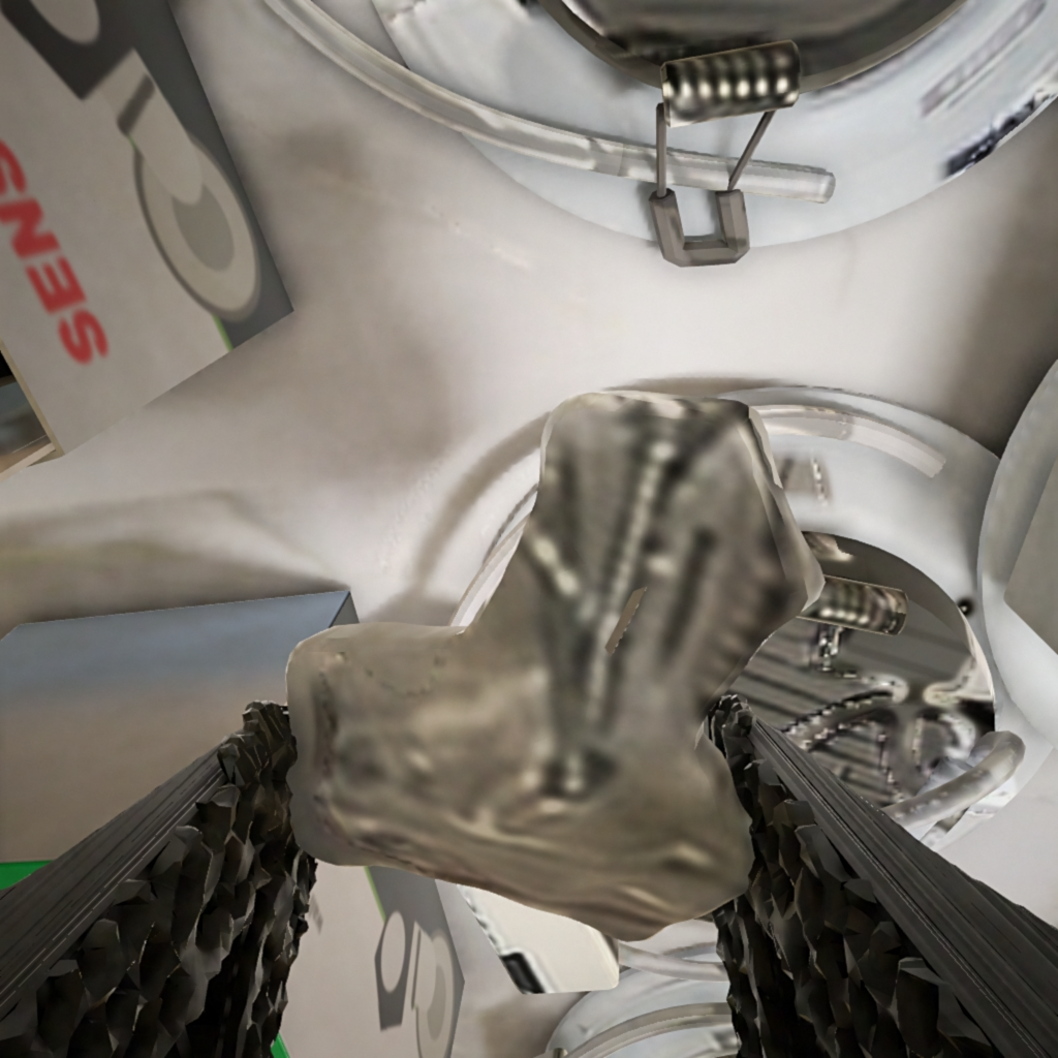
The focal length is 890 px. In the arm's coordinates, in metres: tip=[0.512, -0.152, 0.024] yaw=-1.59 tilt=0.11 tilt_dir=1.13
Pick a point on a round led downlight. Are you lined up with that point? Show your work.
Round led downlight: pixel (450, 112)
Spot straight below the gripper: (554, 515)
Gap right in the picture: about -0.016 m
Gap up in the picture: about 0.061 m
Picture right, in the arm's axes = (cos(yaw), sin(yaw)) = (cos(-1.59), sin(-1.59)) = (-0.019, -1.000)
Picture up, in the arm's axes = (-sin(yaw), cos(yaw)) = (1.000, -0.019)
Move = gap right * picture right + gap up * picture up = -0.016 * (-0.019, -1.000) + 0.061 * (1.000, -0.019) = (0.061, 0.015) m
Goal = tip + move = (0.512, -0.152) + (0.061, 0.015) = (0.573, -0.137) m
Length of the move = sqrt(0.061^2 + 0.015^2) = 0.063 m
Lined up (within 0.02 m)? 0.063 >= 0.02, so no
